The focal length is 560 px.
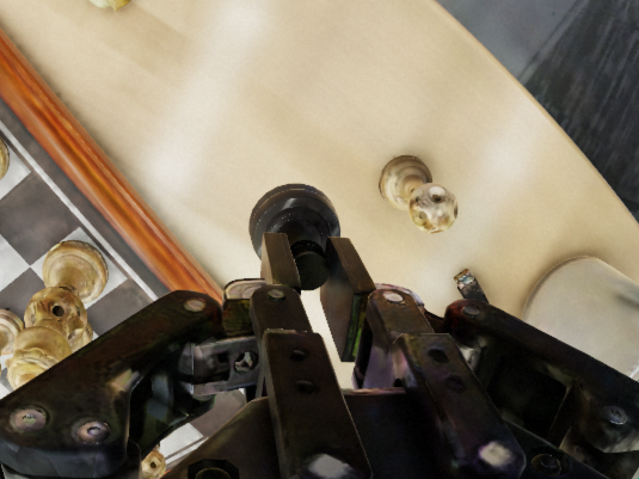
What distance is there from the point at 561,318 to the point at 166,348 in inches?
11.52

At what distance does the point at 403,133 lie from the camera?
1.019ft

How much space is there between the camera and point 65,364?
0.089 m

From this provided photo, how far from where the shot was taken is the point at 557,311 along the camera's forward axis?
33.6 cm

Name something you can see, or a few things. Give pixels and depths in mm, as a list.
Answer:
- tall queen [66, 275]: 264 mm

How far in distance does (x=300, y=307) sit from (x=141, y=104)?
0.651 feet

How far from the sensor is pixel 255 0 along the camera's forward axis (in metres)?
0.267

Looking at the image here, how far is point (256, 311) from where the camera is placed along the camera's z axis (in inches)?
4.63

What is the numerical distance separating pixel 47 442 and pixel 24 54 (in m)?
0.248

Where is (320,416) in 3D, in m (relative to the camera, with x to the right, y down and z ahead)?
(0.001, 0.027, 0.082)

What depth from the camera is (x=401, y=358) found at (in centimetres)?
10.4

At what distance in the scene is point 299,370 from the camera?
92mm

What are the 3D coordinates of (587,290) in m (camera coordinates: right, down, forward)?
(0.170, 0.032, 0.327)

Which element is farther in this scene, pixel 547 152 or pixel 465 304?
pixel 547 152

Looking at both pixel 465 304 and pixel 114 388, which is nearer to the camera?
pixel 114 388

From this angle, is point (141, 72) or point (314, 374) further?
point (141, 72)

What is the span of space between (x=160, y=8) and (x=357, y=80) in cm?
11.1

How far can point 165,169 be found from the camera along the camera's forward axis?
0.960 feet
